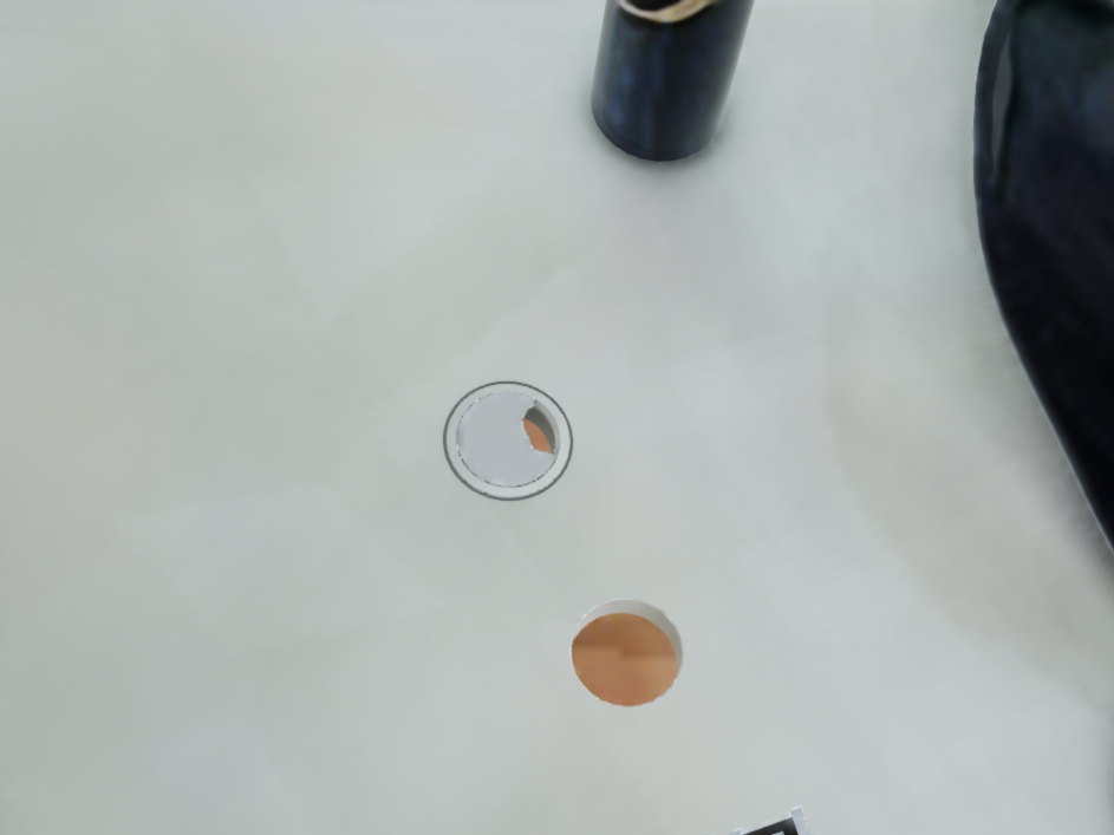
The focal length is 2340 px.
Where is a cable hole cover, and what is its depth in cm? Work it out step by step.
Position in the image: (480, 437)
Endpoints: (485, 396), (520, 486)
Size in pixels = √((520 − 485)² + (486 − 396)²) = 97 px
True size ≈ 5.1 cm
Distance from the camera = focal length × true size / size in pixels = 2340 × 5.1 / 97 = 123.0 cm
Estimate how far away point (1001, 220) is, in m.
1.133
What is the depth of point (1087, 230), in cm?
111.9
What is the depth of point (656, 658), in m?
1.896
